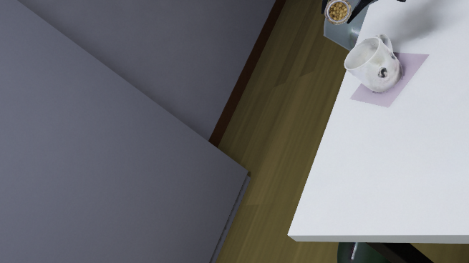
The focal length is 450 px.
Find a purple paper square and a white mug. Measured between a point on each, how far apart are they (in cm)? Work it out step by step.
Purple paper square: pixel (369, 95), depth: about 88.8 cm
White mug: pixel (376, 74), depth: about 82.2 cm
Offset in the image plane: about 3.0 cm
Depth offset = 88.8 - 82.2 = 6.6 cm
Straight-line distance = sqrt(offset in the image plane^2 + depth offset^2) = sqrt(3.0^2 + 6.6^2) = 7.2 cm
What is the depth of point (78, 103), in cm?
208.2
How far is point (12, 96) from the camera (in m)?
1.940
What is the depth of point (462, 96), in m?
0.703
